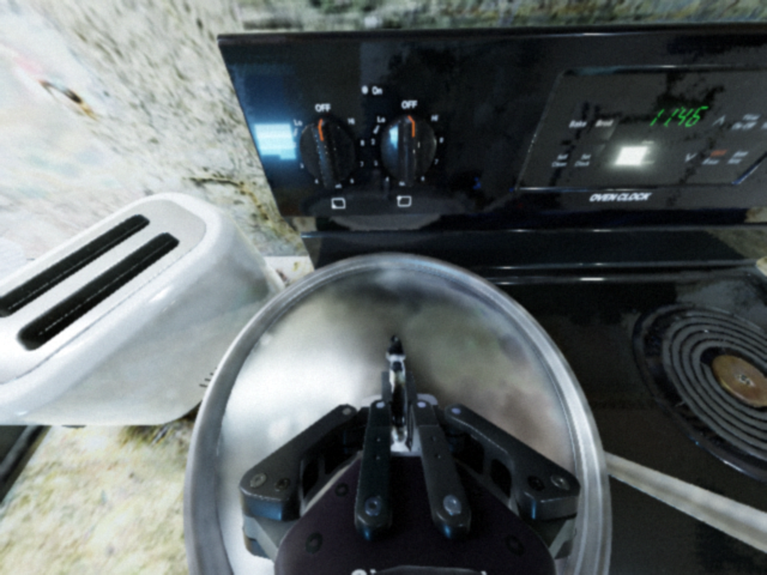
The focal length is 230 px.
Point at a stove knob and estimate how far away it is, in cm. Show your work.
Position in the image: (418, 153)
Edge pixels: (384, 129), (430, 164)
Size in pixels = sqrt((430 - 384)^2 + (164 - 129)^2) = 58 px
Physical size ≈ 5.0 cm
Depth = focal length * physical size / size in pixels = 230 * 5.0 / 58 = 19.8 cm
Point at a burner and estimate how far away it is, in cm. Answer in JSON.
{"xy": [748, 392], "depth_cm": 29.4}
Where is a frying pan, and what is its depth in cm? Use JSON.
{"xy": [702, 506], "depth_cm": 18.4}
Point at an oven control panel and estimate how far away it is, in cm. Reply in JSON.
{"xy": [583, 169], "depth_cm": 23.2}
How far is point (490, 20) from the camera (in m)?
0.203
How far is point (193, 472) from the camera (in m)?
0.166
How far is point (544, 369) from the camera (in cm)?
21.4
